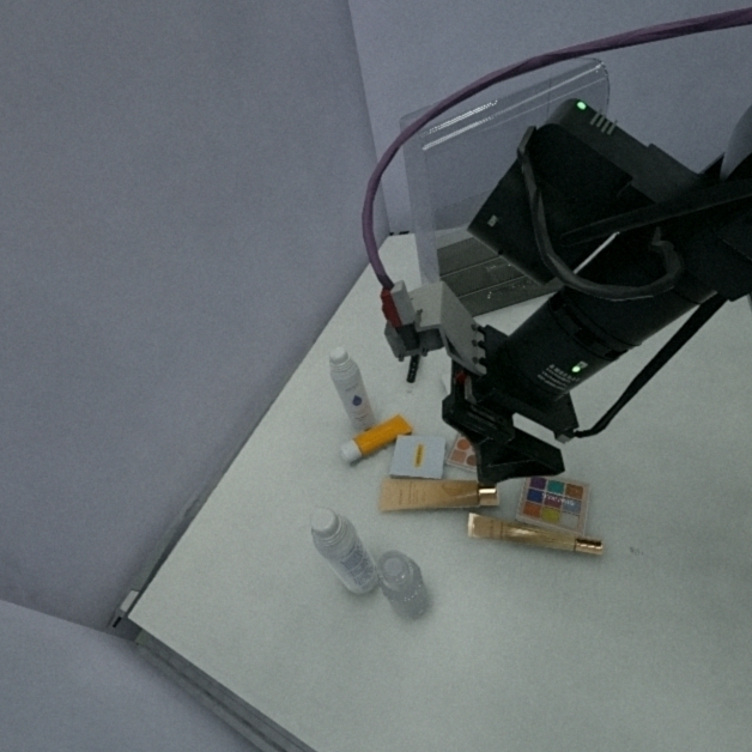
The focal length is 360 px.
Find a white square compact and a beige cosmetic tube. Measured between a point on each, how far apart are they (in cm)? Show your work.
White square compact: pixel (430, 454), depth: about 51.2 cm
Beige cosmetic tube: pixel (406, 498), depth: about 48.1 cm
Difference in the image plane: about 6.9 cm
Depth difference = 51.2 - 48.1 = 3.1 cm
Total distance = sqrt(difference in the image plane^2 + depth difference^2) = sqrt(6.9^2 + 3.1^2) = 7.6 cm
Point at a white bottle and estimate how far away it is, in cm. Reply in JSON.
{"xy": [351, 551], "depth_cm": 35.9}
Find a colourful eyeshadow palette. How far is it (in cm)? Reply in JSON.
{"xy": [550, 498], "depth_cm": 42.4}
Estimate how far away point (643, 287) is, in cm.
14.8
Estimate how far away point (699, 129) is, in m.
0.71
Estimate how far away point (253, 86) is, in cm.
60.4
